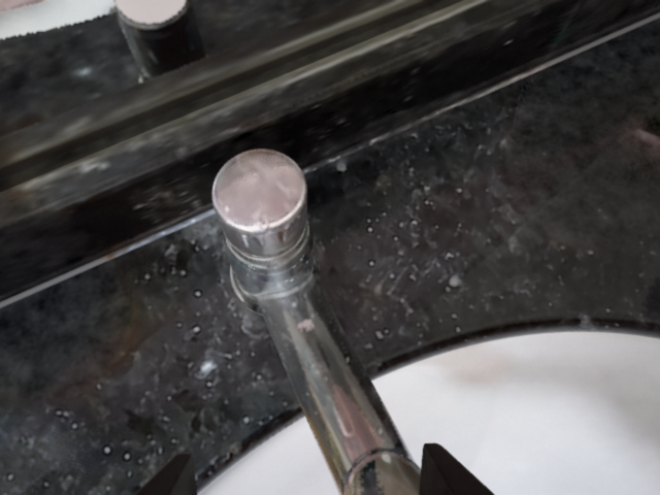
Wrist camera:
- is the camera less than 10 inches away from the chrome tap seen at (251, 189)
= Yes.
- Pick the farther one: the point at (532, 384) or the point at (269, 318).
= point at (532, 384)
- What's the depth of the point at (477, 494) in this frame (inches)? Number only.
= 3.4
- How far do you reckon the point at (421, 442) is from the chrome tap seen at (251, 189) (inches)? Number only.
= 8.9
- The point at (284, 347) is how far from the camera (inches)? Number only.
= 8.1
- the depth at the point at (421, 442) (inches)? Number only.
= 13.6
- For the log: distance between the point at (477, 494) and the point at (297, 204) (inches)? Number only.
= 4.5
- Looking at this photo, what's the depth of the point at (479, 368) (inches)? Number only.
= 12.1
